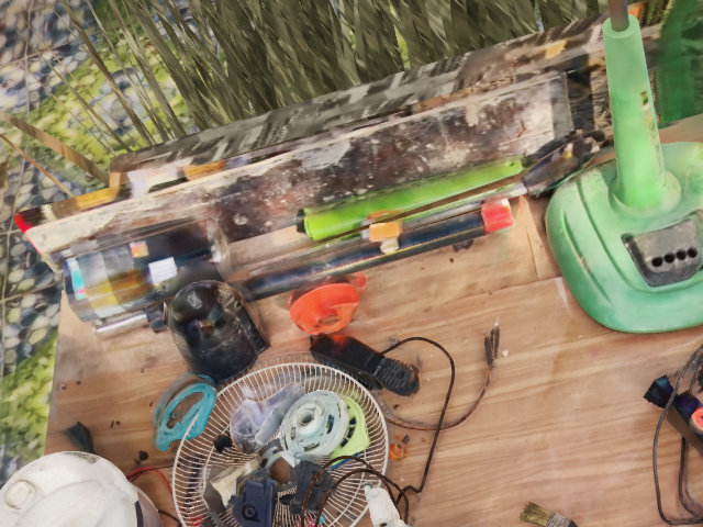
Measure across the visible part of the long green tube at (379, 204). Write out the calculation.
Real span ≈ 39.5 cm
Endpoints: (297, 232), (517, 159)
Apparent span = sqrt((517 - 297)^2 + (232 - 159)^2) = 232 px
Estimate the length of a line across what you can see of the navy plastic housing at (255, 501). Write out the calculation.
Real span ≈ 6.5 cm
Endpoints: (232, 501), (276, 501)
Apparent span = 276 - 232 = 44 px
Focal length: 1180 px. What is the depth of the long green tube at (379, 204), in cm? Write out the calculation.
Depth = focal length * real span / apparent span = 1180 * 39.5 / 232 = 200.9 cm
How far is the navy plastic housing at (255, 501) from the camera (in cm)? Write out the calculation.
Depth = focal length * real span / apparent span = 1180 * 6.5 / 44 = 174.3 cm
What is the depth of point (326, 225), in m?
2.013
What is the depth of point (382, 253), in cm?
194.7
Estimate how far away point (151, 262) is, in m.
1.982
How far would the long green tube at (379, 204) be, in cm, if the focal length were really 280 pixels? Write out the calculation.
Depth = focal length * real span / apparent span = 280 * 39.5 / 232 = 47.7 cm
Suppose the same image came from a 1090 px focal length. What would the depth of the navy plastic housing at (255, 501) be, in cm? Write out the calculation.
Depth = focal length * real span / apparent span = 1090 * 6.5 / 44 = 161.0 cm
